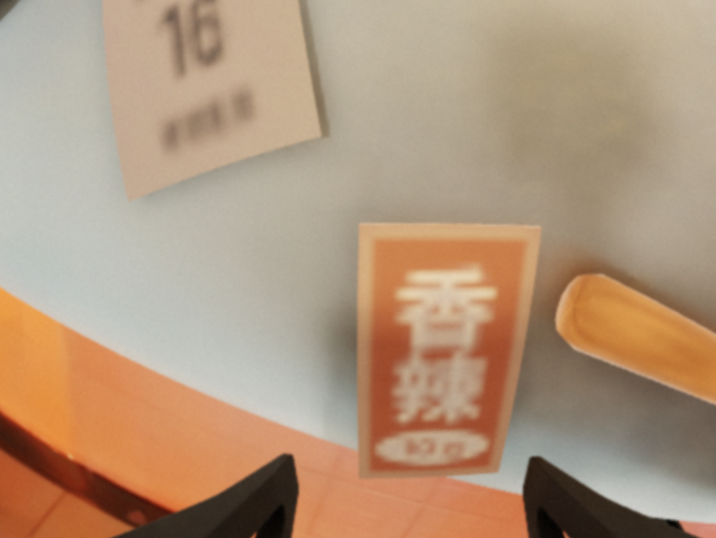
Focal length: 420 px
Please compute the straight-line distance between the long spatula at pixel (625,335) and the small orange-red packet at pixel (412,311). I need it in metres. roughly 0.06 m
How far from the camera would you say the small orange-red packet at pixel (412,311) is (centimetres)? roughly 11 cm
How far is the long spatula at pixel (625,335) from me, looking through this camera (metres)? roughly 0.08 m
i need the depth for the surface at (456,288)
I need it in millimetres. roughly 110 mm
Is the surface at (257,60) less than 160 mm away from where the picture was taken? yes
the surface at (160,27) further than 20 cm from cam no
